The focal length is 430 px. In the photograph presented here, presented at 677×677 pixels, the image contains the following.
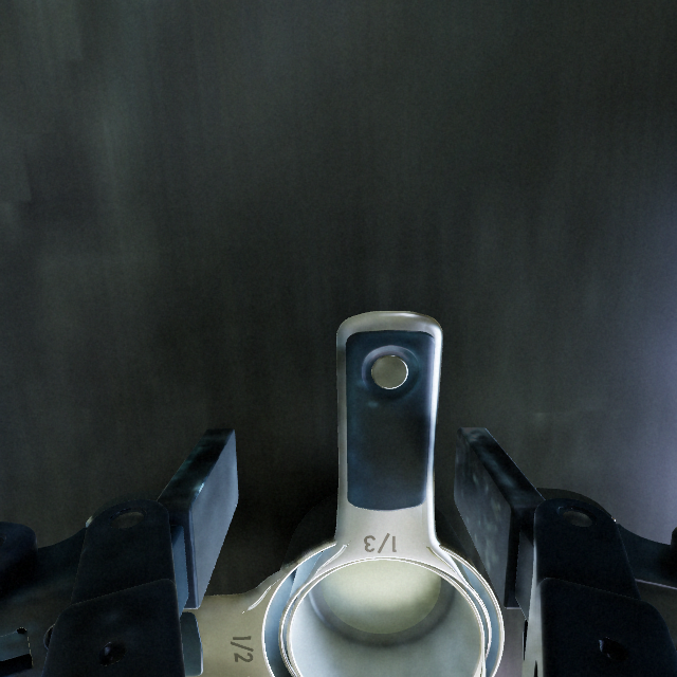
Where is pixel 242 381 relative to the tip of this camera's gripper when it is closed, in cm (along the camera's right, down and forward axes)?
(-3.5, -1.7, 3.0)

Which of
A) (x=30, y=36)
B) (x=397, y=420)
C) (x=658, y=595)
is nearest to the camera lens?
(x=658, y=595)

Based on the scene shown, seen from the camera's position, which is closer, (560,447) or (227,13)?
(227,13)

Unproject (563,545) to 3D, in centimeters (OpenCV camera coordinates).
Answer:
(3.2, 3.0, 6.2)

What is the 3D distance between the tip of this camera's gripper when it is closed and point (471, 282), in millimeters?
69

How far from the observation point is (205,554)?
85 mm

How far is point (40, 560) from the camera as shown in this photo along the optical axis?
67 millimetres

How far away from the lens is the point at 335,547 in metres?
0.12

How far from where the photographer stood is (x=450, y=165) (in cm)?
13.5

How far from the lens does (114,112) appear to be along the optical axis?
133mm

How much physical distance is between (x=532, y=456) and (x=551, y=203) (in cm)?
8.6

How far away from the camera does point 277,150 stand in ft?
0.44

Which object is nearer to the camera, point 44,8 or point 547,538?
point 547,538

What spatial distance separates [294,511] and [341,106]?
13.8cm

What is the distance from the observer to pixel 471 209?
13.7cm

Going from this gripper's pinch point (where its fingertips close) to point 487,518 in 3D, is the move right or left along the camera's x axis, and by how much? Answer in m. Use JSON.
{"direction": "right", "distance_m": 0.029}

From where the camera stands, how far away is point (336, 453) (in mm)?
154

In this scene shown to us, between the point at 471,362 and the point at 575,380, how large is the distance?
1.44 inches

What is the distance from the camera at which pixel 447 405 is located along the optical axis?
0.15 meters

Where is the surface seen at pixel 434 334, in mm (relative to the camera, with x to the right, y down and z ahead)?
(23, -1, 103)

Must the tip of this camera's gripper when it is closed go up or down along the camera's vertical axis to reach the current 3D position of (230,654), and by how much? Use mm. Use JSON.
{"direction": "down", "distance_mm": 63}

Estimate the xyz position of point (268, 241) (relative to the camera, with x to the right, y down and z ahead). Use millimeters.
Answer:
(-23, -31, 140)

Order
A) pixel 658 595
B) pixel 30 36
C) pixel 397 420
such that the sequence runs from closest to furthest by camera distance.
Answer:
pixel 658 595 < pixel 397 420 < pixel 30 36

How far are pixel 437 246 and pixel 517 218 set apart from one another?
0.03 metres

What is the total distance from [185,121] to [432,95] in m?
0.08

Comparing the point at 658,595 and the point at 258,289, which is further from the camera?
the point at 258,289

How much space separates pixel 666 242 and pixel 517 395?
2.64 inches
